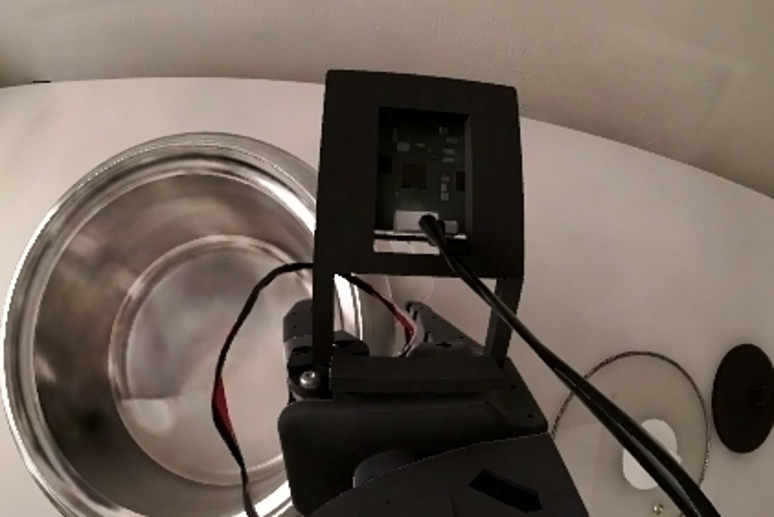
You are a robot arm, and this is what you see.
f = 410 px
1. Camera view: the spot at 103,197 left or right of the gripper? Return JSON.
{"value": "left"}
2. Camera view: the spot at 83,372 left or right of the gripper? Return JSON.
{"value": "left"}
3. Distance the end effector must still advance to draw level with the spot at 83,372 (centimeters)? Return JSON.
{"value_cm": 1.3}
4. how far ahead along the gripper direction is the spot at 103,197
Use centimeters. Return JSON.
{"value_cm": 3.7}
